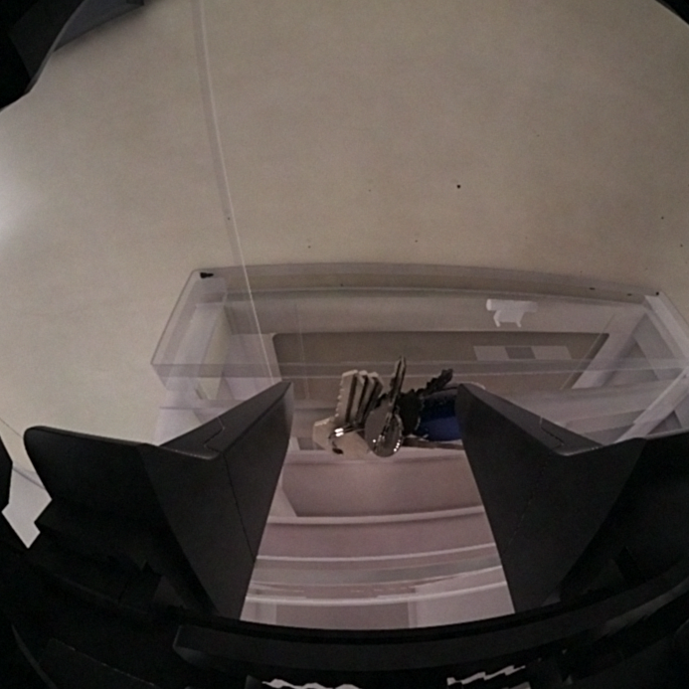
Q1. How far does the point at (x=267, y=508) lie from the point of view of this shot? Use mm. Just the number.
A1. 82

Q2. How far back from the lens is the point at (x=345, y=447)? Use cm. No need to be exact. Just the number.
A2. 13

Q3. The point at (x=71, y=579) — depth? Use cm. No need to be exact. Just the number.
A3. 3

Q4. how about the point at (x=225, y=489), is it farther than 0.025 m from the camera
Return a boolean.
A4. True

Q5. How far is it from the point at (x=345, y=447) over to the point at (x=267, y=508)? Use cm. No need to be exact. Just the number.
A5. 6

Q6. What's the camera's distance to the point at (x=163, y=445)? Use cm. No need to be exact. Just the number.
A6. 6

